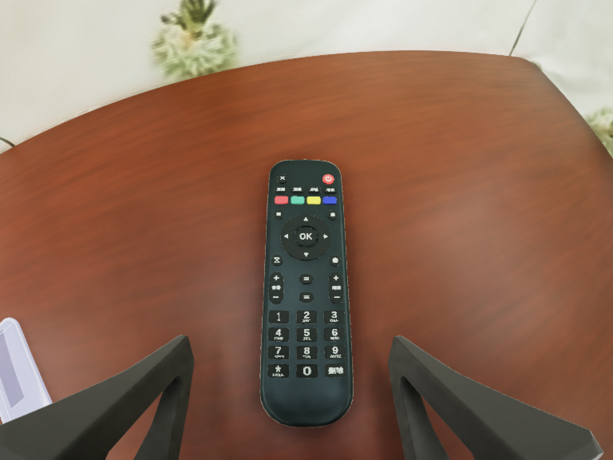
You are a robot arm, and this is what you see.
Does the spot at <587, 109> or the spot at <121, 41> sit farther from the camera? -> spot at <587, 109>
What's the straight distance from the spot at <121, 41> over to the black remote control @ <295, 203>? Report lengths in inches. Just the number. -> 7.5
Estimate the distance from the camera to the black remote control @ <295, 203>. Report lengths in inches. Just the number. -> 6.6
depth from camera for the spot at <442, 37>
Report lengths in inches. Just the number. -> 10.9
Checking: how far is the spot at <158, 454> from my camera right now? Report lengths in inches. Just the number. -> 2.8
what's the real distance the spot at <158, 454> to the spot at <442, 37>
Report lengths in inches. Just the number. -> 15.7
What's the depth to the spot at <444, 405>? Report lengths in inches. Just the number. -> 2.5
